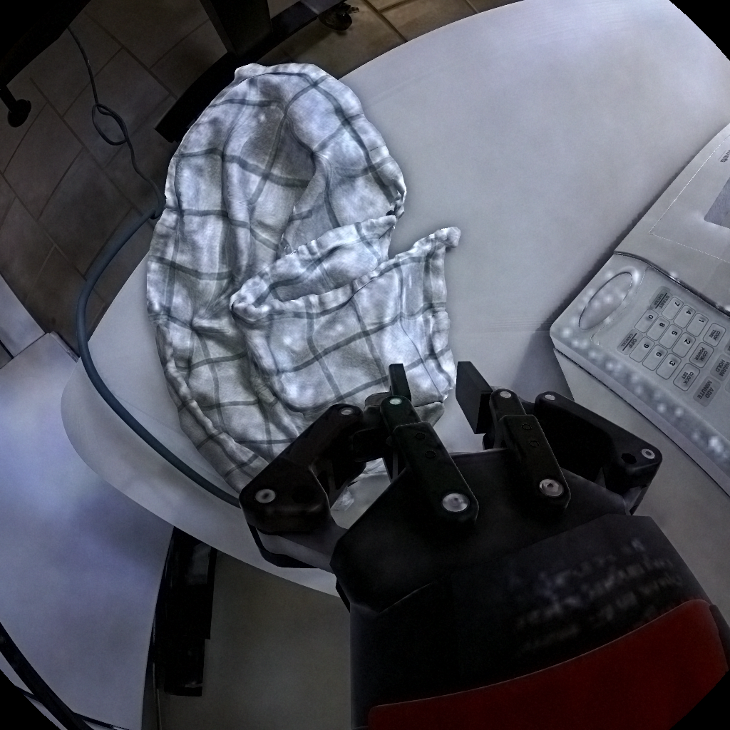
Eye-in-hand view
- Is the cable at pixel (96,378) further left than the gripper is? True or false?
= true
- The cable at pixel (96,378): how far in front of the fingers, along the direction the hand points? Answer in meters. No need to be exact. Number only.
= 0.02
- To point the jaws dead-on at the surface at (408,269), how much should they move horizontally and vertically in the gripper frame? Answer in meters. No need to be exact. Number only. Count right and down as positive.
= [-0.01, -0.05]
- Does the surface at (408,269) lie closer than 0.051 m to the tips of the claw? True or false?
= false
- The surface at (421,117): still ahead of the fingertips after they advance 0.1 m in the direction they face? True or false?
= false
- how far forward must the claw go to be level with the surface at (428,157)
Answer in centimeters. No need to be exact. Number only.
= 6
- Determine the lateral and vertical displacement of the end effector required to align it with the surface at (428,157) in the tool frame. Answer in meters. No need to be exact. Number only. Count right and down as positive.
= [0.01, -0.13]
